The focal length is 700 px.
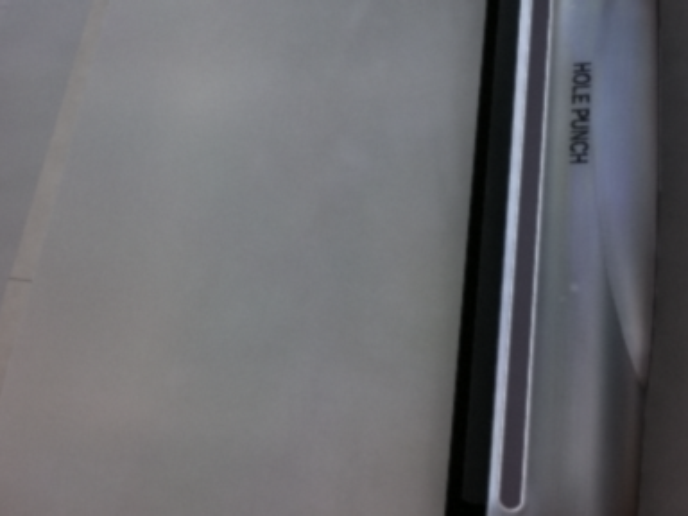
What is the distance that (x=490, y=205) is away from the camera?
240 mm

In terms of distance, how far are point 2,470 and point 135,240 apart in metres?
0.100

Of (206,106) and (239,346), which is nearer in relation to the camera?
(239,346)

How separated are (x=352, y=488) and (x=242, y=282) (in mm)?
86

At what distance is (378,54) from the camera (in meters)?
0.288

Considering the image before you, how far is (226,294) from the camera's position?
10.54 inches

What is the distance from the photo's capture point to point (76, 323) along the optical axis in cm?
27.5

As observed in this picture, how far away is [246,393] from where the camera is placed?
0.837ft

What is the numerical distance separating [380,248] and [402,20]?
0.100 m

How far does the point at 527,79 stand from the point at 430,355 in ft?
0.327

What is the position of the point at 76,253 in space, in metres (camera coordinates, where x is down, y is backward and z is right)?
(-0.002, -0.285, -0.110)

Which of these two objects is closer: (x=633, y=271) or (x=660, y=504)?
(x=633, y=271)

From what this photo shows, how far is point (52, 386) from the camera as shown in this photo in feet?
0.883

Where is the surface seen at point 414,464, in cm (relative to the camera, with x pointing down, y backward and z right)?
(7.1, -23.7, 2.4)

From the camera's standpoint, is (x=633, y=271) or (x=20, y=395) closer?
(x=633, y=271)

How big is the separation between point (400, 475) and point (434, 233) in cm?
8.8

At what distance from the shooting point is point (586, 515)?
0.184 m

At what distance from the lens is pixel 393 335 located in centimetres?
25.2

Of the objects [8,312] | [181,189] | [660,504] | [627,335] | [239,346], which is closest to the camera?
[627,335]

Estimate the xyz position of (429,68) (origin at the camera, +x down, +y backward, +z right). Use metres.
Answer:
(-0.076, -0.282, 0.034)

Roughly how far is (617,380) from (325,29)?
0.612ft

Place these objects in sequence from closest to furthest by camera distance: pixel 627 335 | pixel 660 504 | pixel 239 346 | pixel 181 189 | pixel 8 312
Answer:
pixel 627 335
pixel 660 504
pixel 239 346
pixel 181 189
pixel 8 312

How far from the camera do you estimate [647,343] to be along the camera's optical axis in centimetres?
19.3
